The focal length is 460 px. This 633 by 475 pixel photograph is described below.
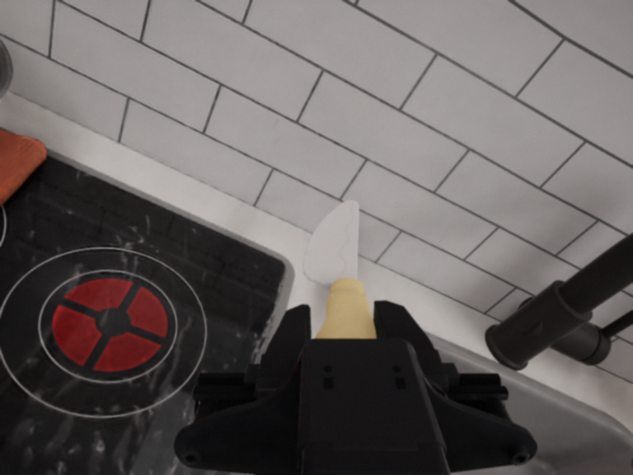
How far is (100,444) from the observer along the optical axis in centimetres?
18.6

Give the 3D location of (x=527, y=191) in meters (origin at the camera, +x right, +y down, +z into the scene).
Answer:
(0.132, -0.029, 0.291)

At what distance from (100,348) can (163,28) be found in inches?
6.81

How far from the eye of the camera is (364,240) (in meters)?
0.335

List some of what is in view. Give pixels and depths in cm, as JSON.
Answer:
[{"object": "toy knife", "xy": [340, 252], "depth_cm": 23.7}]

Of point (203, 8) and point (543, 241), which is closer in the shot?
point (203, 8)

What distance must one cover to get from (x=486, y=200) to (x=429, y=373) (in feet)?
0.614

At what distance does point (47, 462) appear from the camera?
17.4 cm

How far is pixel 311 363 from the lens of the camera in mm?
110

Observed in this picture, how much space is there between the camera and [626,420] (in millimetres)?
358

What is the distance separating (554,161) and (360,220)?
12.5 centimetres

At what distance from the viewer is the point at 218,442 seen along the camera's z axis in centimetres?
13.0

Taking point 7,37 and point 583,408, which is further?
point 583,408

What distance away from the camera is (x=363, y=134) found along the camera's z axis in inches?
11.08

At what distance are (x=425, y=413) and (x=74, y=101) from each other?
11.54 inches

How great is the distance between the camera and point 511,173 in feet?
0.933

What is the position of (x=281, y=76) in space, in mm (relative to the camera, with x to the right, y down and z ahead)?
(-20, -92, 265)
